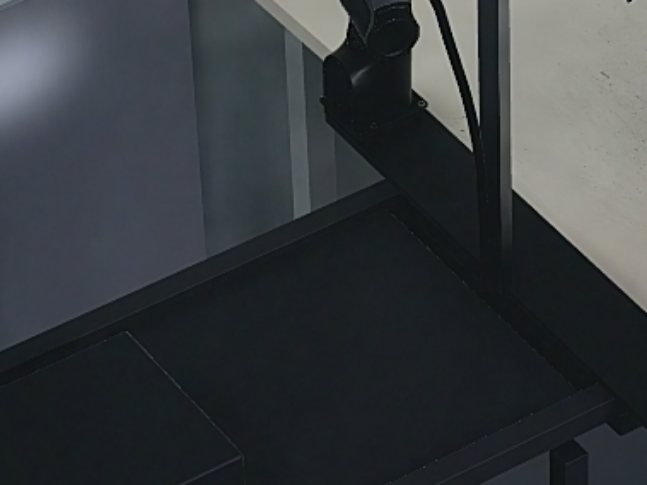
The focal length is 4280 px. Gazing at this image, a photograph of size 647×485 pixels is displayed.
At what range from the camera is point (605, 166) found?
15.437 ft

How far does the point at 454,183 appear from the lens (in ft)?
15.226

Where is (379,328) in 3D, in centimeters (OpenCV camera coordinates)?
(5.9, 9.1, 450.0)

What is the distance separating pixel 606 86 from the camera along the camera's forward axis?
4.812 metres

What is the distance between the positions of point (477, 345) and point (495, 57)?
336mm

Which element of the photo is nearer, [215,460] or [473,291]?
[215,460]

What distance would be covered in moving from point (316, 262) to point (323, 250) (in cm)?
2.1

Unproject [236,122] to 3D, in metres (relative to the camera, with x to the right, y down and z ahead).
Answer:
(-0.108, -0.150, 5.328)

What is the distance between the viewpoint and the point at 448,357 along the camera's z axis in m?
4.461

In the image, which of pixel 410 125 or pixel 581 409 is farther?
pixel 410 125

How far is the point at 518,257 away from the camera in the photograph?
14.911ft

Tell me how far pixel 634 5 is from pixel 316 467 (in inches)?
33.35

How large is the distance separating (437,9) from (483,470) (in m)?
0.474

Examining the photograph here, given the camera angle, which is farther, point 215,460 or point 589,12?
point 589,12

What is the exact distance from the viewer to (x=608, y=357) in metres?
4.419

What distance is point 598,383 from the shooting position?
4.408 metres

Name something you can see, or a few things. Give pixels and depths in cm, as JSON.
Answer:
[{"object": "black cable", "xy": [480, 180], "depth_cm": 441.9}]

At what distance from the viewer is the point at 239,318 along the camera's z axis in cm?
452.0
